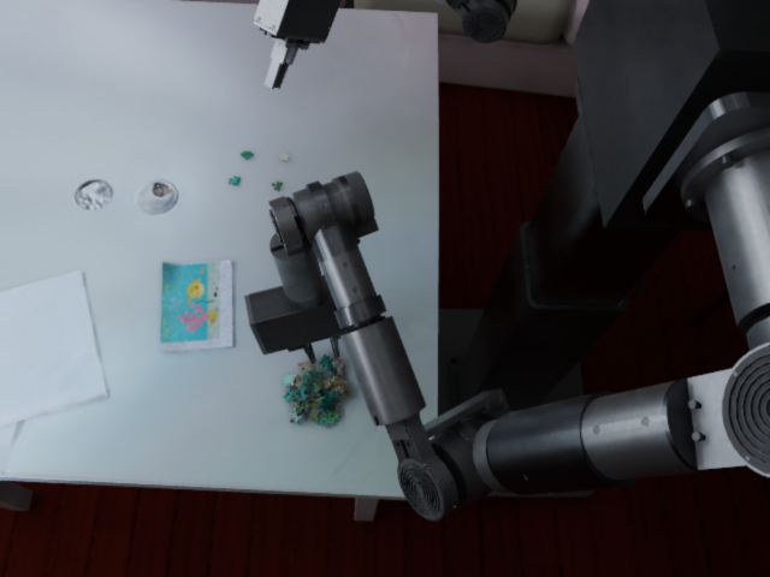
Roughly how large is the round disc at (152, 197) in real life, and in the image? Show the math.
Physical span ≈ 6.8 cm
Endpoints: (134, 197), (177, 197)
Span in pixels = 177 − 134 = 43 px
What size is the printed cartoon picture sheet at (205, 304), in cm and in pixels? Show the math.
Physical span ≈ 10.4 cm
Endpoints: (161, 305), (232, 304)
Span in pixels = √((232 − 161)² + (305 − 304)²) = 71 px
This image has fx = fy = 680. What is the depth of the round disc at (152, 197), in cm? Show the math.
Distance from the camera = focal length × physical span ÷ span in pixels = 680 × 6.8 ÷ 43 = 107.5 cm
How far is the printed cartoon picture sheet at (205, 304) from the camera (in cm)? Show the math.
Distance from the camera = focal length × physical span ÷ span in pixels = 680 × 10.4 ÷ 71 = 99.6 cm
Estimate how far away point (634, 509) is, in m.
1.659
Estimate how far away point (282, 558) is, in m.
1.569
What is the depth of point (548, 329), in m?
1.128
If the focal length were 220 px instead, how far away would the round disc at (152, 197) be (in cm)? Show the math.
Distance from the camera = focal length × physical span ÷ span in pixels = 220 × 6.8 ÷ 43 = 34.8 cm
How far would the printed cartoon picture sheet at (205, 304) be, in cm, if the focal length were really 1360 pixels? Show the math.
Distance from the camera = focal length × physical span ÷ span in pixels = 1360 × 10.4 ÷ 71 = 199.2 cm
